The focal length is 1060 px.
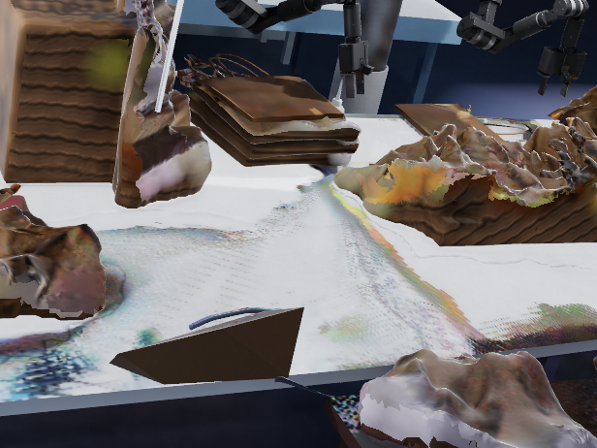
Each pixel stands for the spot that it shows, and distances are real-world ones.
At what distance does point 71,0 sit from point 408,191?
96.3 centimetres

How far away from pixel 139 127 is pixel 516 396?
3.298 feet

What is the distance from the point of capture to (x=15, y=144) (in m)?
2.432

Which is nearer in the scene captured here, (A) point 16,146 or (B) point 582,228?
(A) point 16,146

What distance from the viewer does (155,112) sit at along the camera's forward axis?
8.034ft

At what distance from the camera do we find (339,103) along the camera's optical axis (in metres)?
3.084

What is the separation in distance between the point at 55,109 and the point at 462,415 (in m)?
1.170

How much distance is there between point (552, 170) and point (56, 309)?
1.532 metres

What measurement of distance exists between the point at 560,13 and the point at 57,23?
1.608 meters

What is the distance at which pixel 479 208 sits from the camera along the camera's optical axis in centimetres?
268.3

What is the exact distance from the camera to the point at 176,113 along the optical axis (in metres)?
2.698

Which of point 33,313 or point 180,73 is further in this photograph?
point 180,73

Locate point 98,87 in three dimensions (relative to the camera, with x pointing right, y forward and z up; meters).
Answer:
(-0.466, 2.444, 0.317)

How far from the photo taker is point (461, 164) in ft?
8.995

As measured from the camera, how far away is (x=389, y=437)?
1911 mm

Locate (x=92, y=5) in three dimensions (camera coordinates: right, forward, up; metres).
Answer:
(-0.492, 2.495, 0.521)

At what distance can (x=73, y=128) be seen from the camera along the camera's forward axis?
8.107 feet

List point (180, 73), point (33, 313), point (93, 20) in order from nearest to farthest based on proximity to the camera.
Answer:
point (33, 313)
point (93, 20)
point (180, 73)

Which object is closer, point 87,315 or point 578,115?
point 87,315

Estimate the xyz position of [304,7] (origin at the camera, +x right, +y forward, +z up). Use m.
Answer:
(0.018, 2.986, 0.618)

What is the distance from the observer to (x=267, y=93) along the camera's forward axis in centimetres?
289.6

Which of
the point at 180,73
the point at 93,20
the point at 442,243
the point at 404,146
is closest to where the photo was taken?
the point at 93,20

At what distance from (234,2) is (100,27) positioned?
746 millimetres
